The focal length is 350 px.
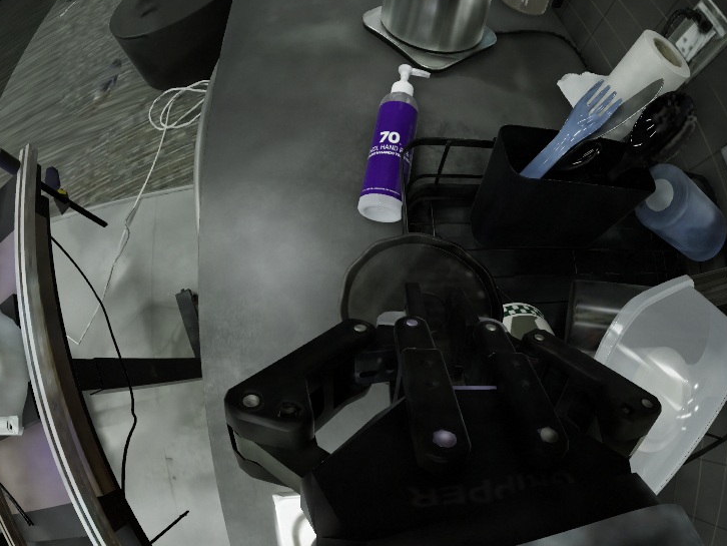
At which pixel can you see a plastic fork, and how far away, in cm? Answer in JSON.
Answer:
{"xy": [553, 152], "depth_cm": 24.6}

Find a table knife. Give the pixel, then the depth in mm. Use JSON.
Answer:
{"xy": [637, 104], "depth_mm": 191}

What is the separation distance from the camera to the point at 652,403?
77 millimetres

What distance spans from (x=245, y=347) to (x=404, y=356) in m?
0.287

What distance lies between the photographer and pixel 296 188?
0.382m

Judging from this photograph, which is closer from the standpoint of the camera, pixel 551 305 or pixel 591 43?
pixel 551 305

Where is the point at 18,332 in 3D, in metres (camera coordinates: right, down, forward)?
(-0.438, 0.075, 0.285)

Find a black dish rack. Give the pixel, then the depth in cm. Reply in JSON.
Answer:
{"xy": [418, 142], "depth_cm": 26.2}

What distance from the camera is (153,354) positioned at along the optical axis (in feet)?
3.832

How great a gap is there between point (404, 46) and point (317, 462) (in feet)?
1.643

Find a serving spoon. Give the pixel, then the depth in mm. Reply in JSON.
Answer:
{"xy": [659, 142], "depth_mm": 193}

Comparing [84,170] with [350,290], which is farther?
[84,170]

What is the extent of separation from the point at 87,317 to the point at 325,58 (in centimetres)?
146.9

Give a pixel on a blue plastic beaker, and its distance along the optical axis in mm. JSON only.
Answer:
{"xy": [673, 216], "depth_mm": 235}

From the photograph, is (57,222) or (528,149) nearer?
(528,149)

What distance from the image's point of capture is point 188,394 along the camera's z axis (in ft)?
3.741

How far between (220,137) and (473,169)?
31.6 centimetres

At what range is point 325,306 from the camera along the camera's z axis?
1.164ft

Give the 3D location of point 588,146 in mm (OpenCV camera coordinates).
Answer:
(187, -105, 236)

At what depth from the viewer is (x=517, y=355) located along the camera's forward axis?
9.7 centimetres

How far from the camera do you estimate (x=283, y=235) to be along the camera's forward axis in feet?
1.215

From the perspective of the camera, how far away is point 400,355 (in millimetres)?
104
